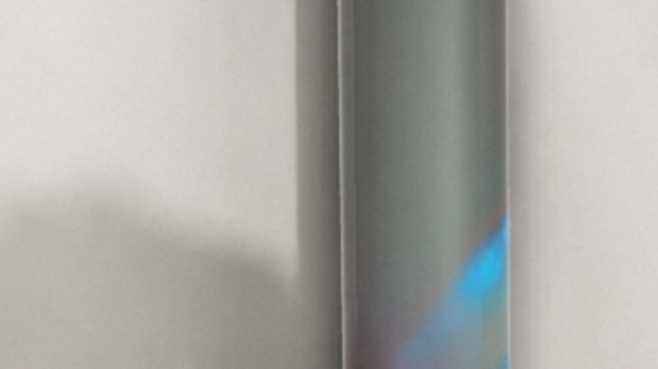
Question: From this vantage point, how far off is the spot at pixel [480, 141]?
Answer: ~0.136m

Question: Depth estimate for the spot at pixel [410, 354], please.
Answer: ~0.134m

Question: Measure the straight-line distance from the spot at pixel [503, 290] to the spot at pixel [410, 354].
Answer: ~0.015m

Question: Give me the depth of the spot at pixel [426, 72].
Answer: ~0.135m

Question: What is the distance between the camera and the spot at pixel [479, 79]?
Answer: ~0.137m

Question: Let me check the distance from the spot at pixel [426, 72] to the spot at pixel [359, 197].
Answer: ~0.017m

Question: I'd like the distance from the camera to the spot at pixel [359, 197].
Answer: ~0.139m

